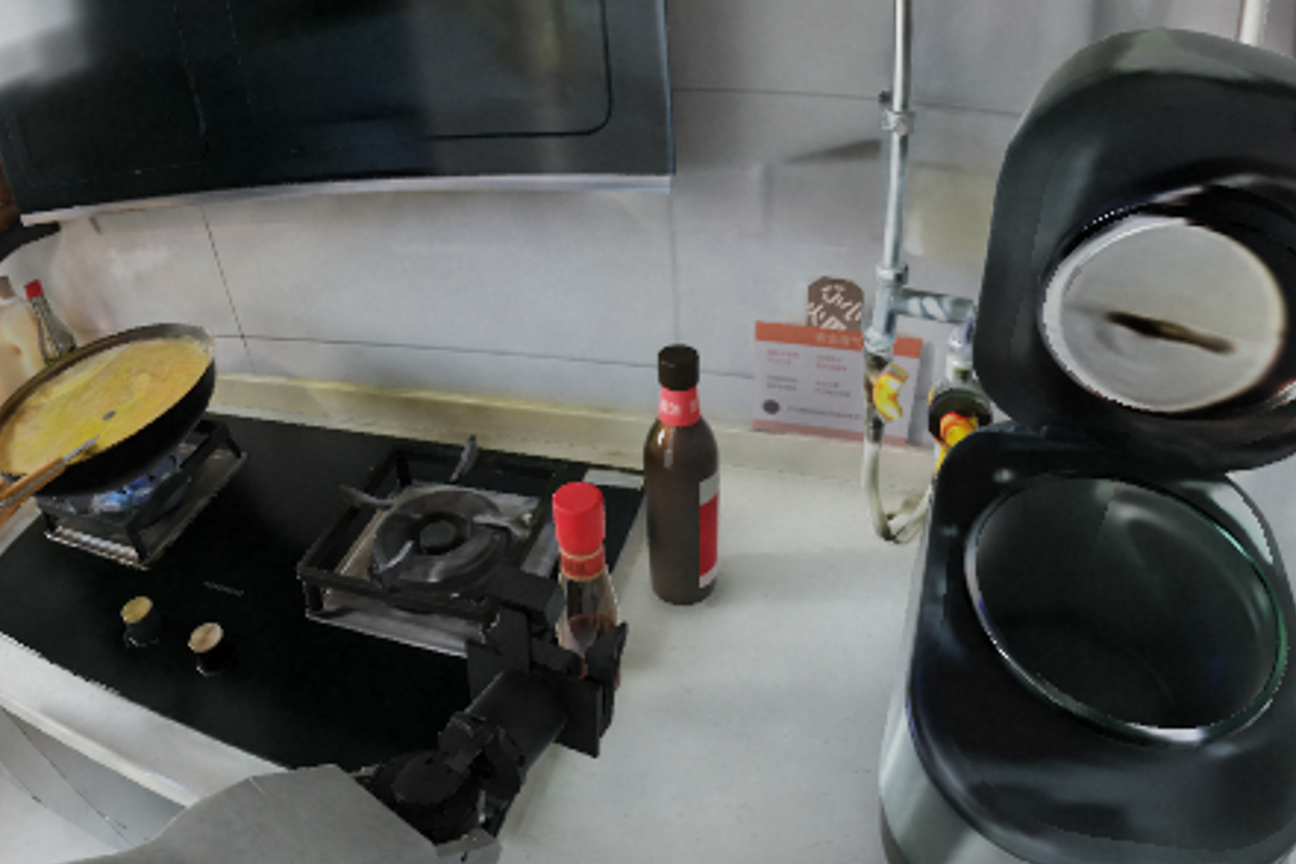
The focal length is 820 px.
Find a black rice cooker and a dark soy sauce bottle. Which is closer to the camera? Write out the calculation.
Black rice cooker: pixel (1224, 207), depth ≈ 31.8 cm
Dark soy sauce bottle: pixel (692, 562), depth ≈ 70.8 cm
Compare the depths: 31.8 < 70.8
Closer: black rice cooker
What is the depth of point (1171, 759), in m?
0.341
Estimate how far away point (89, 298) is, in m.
1.099
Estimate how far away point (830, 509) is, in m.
0.829
